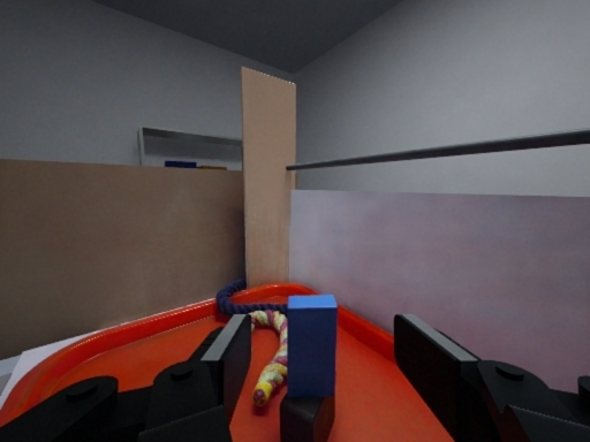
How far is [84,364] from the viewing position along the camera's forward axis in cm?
21.9

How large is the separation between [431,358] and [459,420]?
1.5 centimetres

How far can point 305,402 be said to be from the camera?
13.6cm

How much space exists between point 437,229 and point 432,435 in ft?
0.503

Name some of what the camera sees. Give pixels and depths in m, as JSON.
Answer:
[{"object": "blue block", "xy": [310, 313], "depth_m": 0.130}]

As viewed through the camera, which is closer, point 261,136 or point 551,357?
point 551,357

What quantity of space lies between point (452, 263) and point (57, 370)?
14.38 inches

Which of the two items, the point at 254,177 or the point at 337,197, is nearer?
the point at 337,197

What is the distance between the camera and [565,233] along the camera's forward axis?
143mm

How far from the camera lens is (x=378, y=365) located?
22.0cm

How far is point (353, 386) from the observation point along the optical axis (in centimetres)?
19.7

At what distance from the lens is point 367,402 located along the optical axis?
0.598ft

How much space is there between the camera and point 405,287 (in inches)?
9.11

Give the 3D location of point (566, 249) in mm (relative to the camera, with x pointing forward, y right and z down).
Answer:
(143, 173, 18)

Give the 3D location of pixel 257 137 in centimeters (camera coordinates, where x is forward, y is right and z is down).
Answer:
(33.1, -5.5, -12.3)

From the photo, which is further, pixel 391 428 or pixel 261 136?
pixel 261 136

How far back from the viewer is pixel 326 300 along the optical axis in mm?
136

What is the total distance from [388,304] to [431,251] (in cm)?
7.9
